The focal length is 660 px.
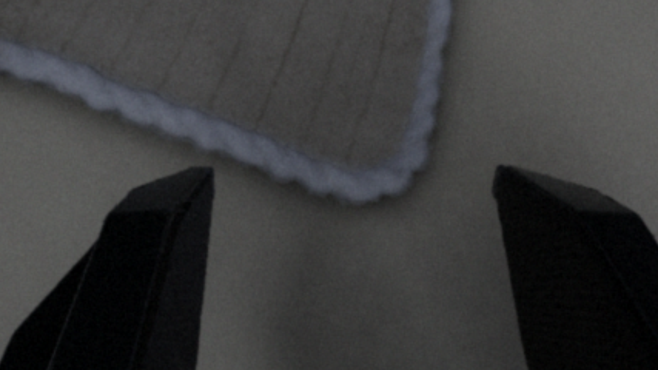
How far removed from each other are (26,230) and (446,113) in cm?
11.2

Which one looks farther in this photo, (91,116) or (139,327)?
(91,116)

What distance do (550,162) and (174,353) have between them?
14.0 centimetres

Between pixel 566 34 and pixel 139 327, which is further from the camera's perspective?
pixel 566 34

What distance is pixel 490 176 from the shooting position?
18.1cm

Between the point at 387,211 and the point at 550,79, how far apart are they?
74 millimetres

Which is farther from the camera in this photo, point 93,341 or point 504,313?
point 504,313

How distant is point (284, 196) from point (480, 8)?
9.4 centimetres

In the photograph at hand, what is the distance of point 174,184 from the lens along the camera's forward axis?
93 millimetres

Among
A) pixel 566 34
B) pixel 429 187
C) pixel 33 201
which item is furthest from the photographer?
pixel 566 34

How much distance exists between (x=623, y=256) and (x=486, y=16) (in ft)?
0.487

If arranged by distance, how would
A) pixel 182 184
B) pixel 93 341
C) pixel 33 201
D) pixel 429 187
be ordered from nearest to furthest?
1. pixel 93 341
2. pixel 182 184
3. pixel 33 201
4. pixel 429 187

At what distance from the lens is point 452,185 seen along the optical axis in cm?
17.7

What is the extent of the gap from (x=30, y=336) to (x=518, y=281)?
0.217ft

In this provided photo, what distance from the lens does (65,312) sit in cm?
7.3

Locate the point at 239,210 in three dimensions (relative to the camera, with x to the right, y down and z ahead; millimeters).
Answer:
(-22, 6, 160)

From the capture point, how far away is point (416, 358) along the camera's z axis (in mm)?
154

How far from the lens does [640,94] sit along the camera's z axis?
0.681ft

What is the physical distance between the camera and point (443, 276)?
16.4cm

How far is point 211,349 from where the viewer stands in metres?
0.144

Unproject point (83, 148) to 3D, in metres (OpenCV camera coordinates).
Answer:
(-0.059, -0.009, 0.158)

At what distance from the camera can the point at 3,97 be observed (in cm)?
15.9

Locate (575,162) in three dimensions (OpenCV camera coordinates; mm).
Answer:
(70, -6, 190)
